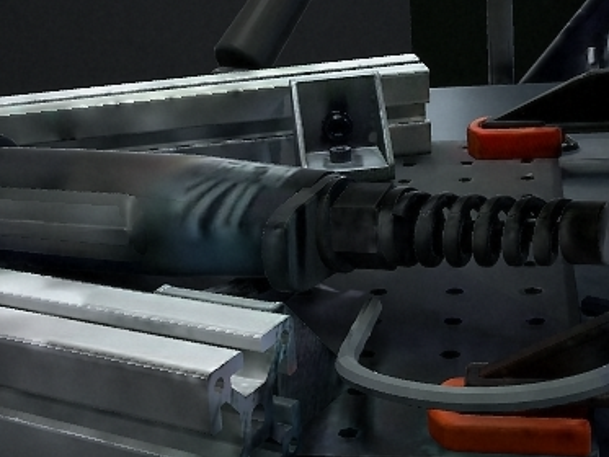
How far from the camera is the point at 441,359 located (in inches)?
15.55

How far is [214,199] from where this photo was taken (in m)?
0.42

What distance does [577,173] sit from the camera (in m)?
0.59

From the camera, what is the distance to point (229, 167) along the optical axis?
428 mm

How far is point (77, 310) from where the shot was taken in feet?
1.15

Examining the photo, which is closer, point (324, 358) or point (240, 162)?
point (324, 358)

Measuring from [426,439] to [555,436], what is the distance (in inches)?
1.35

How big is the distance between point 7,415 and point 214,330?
0.06 m

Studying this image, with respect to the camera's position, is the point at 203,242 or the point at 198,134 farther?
the point at 198,134

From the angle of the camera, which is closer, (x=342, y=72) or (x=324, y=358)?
(x=324, y=358)

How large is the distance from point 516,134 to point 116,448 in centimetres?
30.8

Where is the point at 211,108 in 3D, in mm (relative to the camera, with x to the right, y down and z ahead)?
(-41, -54, 581)

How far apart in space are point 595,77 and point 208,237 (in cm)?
23.4

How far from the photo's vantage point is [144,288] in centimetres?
46.7

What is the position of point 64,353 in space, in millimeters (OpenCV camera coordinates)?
(-60, 31, 323)

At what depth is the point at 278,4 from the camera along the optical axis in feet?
2.52

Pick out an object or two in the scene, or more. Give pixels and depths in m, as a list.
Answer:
- grey cable [454, 399]: 0.301 m

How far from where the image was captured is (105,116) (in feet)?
1.89
